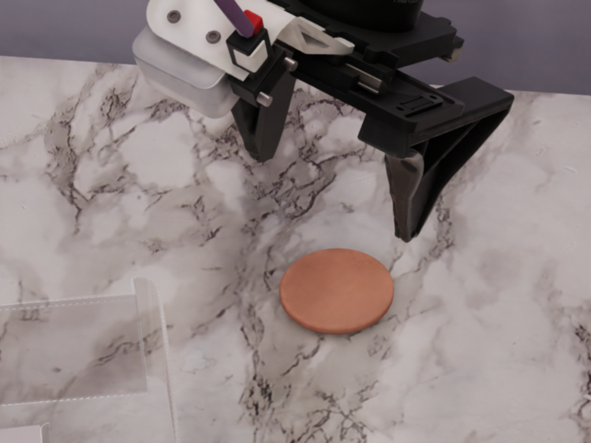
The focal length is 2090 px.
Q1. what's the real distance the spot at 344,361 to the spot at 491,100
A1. 15 cm

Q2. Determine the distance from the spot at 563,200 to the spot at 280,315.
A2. 16 cm

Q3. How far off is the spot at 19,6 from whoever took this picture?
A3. 118 cm

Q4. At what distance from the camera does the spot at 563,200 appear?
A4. 105 cm

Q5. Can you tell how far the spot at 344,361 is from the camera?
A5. 97 cm

